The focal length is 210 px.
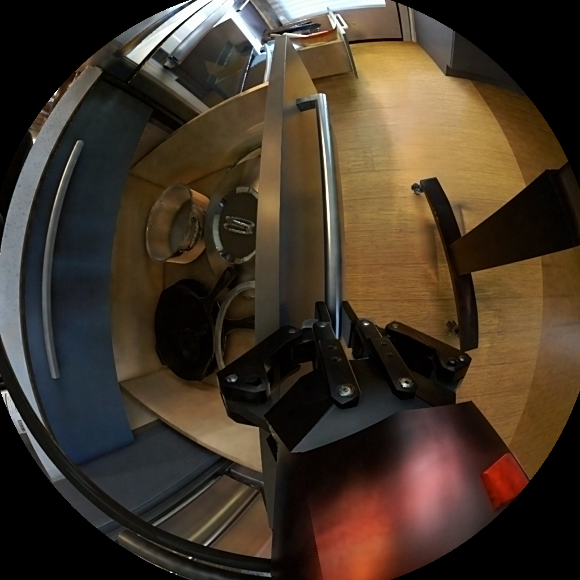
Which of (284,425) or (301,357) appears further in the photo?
(301,357)

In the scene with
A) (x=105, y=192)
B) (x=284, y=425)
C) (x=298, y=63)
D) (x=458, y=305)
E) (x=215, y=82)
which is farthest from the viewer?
(x=458, y=305)

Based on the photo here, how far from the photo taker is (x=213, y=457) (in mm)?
269

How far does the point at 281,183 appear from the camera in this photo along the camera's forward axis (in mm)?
137

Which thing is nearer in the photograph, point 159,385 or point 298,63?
point 298,63

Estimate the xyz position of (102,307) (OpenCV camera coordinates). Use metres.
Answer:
(-0.294, 0.027, 0.240)

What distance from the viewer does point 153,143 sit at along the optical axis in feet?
1.16

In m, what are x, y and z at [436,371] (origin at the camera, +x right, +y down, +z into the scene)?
(0.075, 0.042, 0.084)

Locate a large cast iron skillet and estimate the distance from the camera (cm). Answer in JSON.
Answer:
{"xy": [169, 310], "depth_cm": 55.4}

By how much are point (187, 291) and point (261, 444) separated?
455 millimetres

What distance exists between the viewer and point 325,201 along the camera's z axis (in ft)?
0.52

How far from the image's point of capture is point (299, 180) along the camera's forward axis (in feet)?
0.56

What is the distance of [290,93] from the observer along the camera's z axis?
6.10 inches

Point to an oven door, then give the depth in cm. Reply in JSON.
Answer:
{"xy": [216, 65], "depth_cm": 31.3}

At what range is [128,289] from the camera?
0.47 metres

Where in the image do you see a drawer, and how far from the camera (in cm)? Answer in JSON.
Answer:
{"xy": [86, 417], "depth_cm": 17.7}

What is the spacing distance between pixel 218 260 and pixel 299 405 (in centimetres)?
40.3

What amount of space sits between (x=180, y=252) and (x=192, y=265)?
7.5 cm

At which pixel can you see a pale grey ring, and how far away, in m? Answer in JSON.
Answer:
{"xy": [219, 357], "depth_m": 0.447}

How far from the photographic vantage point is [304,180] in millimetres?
184

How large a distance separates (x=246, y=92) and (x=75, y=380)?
0.55m
